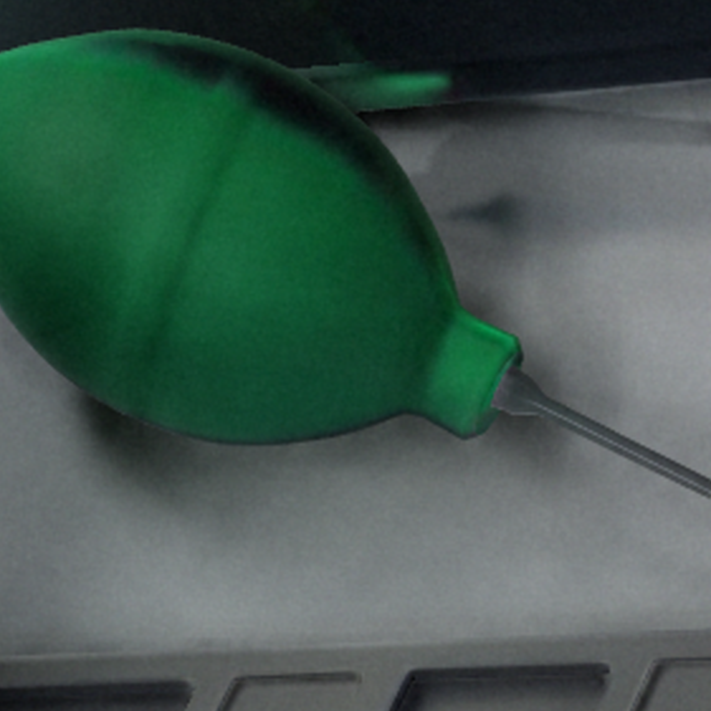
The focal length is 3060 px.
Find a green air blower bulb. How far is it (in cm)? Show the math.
Position in the image: (284, 282)
Edges: (151, 426), (404, 173)
Apparent size = sqrt((404 - 151)^2 + (426 - 173)^2) = 358 px
Physical size: about 5.3 cm
Depth = focal length * physical size / apparent size = 3060 * 5.3 / 358 = 45.3 cm
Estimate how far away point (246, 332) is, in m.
0.436
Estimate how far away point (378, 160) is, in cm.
45.0
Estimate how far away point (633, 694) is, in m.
0.435
